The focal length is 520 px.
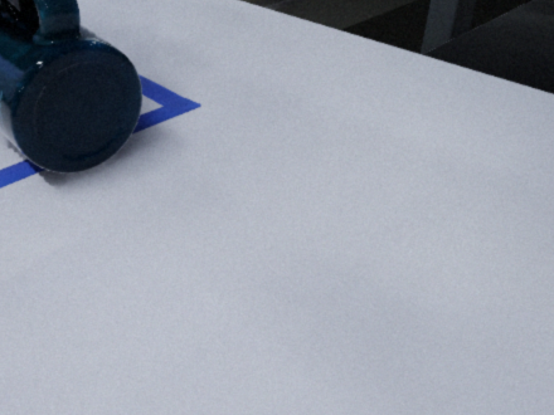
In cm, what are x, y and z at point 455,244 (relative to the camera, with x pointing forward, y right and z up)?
(31.8, 10.5, -2.2)

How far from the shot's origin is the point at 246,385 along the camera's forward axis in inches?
9.33

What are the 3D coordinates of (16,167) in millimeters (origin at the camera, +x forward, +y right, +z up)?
(375, -194, 30)

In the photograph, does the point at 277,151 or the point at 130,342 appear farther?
the point at 277,151

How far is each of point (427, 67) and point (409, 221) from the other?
0.252 m

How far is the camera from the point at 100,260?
29.9cm

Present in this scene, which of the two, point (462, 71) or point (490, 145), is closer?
point (490, 145)

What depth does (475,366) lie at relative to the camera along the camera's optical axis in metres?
0.250

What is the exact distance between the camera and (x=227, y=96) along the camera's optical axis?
474mm

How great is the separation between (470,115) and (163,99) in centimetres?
26.5

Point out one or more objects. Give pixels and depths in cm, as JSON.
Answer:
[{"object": "dark blue mug", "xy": [72, 111], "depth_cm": 33.9}]

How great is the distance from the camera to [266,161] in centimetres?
38.8

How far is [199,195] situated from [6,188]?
13.8 centimetres

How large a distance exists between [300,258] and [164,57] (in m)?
0.335

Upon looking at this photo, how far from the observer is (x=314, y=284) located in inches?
11.37

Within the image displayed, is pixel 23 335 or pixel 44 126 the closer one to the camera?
pixel 23 335

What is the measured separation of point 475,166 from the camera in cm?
38.7

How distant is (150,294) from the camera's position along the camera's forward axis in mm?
279
